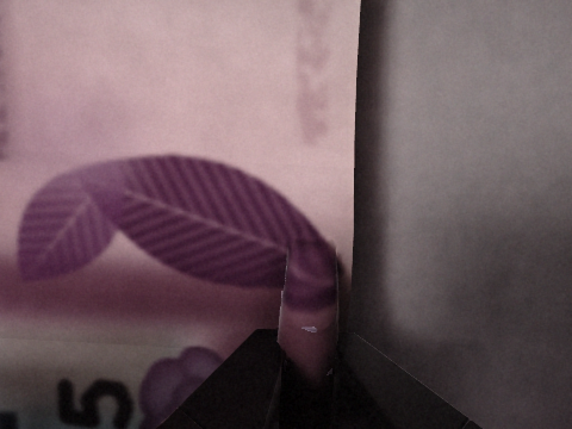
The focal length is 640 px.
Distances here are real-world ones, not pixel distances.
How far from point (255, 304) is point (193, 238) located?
0.02 meters

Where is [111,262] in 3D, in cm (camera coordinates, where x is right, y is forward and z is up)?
(-2.9, 10.5, -0.8)

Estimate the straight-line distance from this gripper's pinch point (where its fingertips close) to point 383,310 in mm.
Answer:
23

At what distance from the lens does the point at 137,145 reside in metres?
0.10

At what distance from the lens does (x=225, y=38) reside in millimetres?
94

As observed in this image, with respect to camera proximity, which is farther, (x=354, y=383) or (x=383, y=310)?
(x=383, y=310)

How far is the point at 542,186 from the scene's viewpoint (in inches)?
4.75

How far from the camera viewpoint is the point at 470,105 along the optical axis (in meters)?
0.12

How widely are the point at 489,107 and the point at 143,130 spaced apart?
0.06 metres

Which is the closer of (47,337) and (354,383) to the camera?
(354,383)

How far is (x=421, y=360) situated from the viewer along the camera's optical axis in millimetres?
130

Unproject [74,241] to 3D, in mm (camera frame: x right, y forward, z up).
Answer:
(-35, 103, -4)

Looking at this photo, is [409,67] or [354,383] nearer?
[354,383]

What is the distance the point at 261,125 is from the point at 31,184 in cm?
3.7

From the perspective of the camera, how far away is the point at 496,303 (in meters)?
0.13

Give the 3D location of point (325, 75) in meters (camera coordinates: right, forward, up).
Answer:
(0.006, 0.096, 0.021)

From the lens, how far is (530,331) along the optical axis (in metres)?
0.13

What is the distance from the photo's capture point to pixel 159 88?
3.77 inches

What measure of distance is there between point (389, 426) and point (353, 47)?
5.3cm

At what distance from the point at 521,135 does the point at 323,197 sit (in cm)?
4.1

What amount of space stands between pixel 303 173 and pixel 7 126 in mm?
46

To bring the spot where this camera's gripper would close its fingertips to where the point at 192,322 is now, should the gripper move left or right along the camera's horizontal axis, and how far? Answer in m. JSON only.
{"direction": "left", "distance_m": 0.018}

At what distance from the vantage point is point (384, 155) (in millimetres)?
117

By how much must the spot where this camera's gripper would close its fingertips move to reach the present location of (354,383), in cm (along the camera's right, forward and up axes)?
(0.7, -2.4, 0.2)
